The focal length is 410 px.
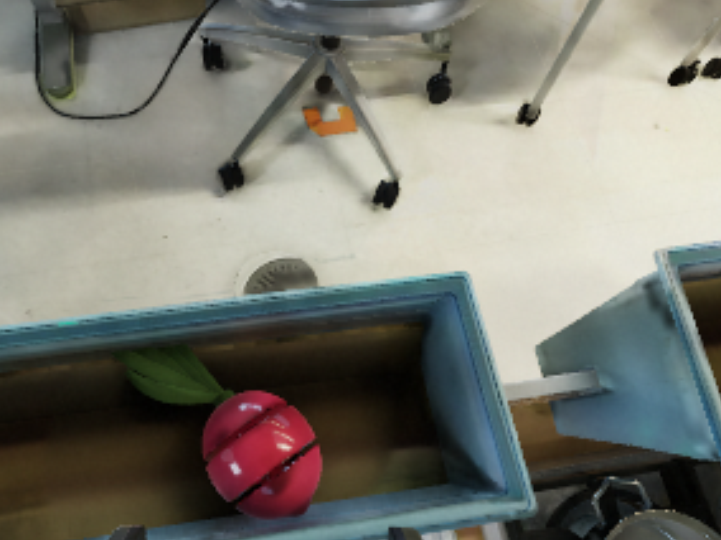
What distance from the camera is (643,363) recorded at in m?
0.234

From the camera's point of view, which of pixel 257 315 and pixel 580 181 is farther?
pixel 580 181

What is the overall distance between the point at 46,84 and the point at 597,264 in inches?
58.57

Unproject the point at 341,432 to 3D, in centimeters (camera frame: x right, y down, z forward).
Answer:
(-1.1, 8.2, 19.1)

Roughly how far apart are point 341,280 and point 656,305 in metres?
0.812

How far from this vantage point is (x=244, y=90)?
1.219 meters

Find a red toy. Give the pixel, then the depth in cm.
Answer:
[242,452], 14.1 cm

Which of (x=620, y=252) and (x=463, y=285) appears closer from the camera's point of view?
(x=463, y=285)

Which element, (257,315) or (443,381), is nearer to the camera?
(257,315)

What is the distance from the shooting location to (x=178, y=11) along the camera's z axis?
4.152 ft

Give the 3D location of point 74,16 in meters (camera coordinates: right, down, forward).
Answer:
(-0.794, -0.664, 1.152)

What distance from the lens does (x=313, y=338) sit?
0.192 metres

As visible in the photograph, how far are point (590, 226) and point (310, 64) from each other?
31.96 inches

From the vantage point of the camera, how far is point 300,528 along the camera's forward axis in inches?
5.21

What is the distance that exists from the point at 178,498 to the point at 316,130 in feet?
3.738

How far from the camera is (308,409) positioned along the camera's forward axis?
19.2 cm

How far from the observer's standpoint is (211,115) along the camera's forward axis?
115.9 cm

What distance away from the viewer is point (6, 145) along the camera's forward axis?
98.7cm
